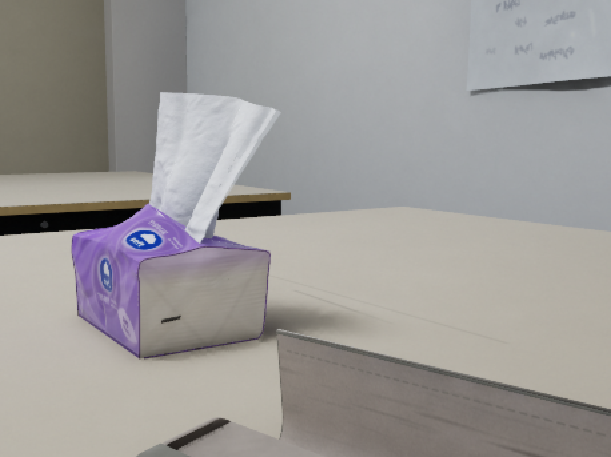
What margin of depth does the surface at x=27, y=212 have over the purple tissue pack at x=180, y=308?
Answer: about 88 centimetres
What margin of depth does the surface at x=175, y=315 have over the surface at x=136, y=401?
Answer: about 7 centimetres
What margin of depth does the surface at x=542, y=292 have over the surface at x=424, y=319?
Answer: about 9 centimetres
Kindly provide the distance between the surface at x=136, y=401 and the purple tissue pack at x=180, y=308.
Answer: about 8 centimetres
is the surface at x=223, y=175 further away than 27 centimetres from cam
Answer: yes
